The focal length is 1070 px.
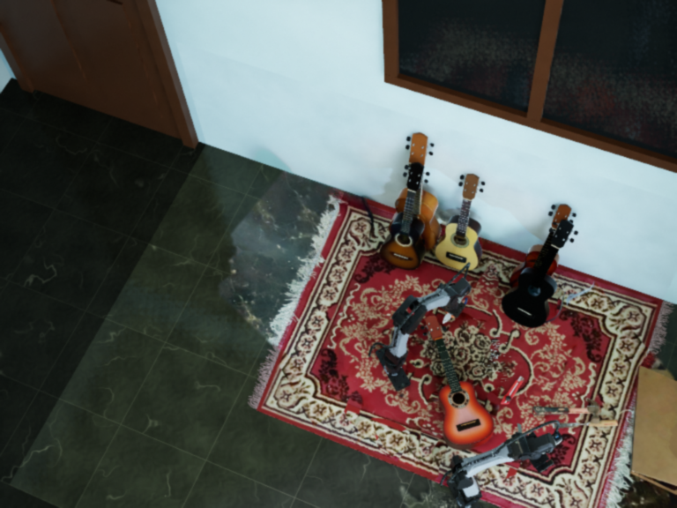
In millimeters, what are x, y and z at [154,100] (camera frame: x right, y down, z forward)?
(-835, -699, 4846)

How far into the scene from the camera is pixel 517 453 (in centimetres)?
371.7

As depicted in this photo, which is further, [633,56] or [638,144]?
[638,144]

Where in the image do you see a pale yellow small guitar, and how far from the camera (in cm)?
[454, 252], 459.7 cm

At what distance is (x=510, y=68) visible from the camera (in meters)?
3.653

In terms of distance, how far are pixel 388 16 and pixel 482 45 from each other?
1.107 feet

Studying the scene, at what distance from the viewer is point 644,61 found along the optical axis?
335.2cm

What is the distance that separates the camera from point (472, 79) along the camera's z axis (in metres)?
3.793

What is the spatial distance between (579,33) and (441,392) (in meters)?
1.629

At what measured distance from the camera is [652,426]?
13.979ft

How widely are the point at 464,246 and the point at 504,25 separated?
4.233ft

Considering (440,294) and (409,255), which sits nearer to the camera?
(440,294)

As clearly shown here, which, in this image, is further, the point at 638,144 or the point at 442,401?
the point at 442,401

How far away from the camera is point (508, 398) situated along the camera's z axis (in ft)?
14.316

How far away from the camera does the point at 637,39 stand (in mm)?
3283

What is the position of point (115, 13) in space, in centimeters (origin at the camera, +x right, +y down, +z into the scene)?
(-91.3, -98.2, 436.0)

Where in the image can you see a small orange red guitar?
(457, 407)

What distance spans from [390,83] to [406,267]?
969 mm

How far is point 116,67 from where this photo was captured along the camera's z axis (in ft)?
15.533

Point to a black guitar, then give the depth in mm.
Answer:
(533,296), 4421 mm

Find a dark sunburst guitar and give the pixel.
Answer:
[407, 242]
